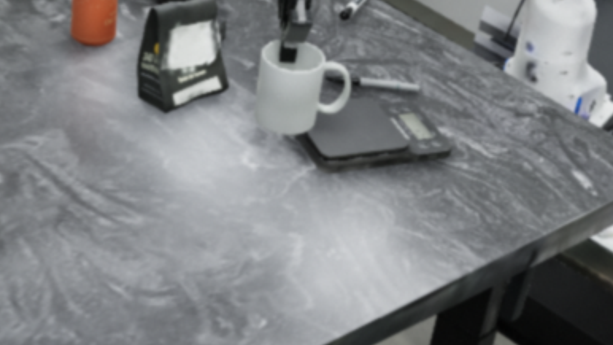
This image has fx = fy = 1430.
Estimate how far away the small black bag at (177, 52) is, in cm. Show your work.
Physical span ~ 14.8 cm
Edges: (170, 1), (185, 104)
Span in the image = sqrt((185 - 170)**2 + (104 - 1)**2) = 104 px
Depth = focal length * physical span / span in the image = 1430 * 14.8 / 104 = 203.5 cm
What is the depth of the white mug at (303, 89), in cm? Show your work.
Physical span ~ 12.4 cm
Edges: (257, 83), (349, 95)
Span in the image = sqrt((349 - 257)**2 + (95 - 83)**2) = 93 px
Depth = focal length * physical span / span in the image = 1430 * 12.4 / 93 = 190.7 cm
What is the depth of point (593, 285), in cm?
292.5
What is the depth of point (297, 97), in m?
1.796
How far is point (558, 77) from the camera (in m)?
2.251
